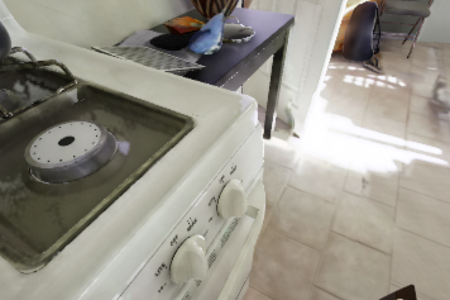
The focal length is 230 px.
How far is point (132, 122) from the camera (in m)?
0.33
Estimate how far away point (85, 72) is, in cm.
37.6
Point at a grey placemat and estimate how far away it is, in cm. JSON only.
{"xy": [142, 41], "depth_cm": 89.4}
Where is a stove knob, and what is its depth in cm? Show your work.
Position in the image: (230, 208)
Opposite edges: (217, 199), (246, 199)
Apparent size = 246 - 217 = 29 px
True size ≈ 3.5 cm
Distance = focal length * true size / apparent size = 230 * 3.5 / 29 = 27.8 cm
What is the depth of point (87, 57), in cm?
39.0
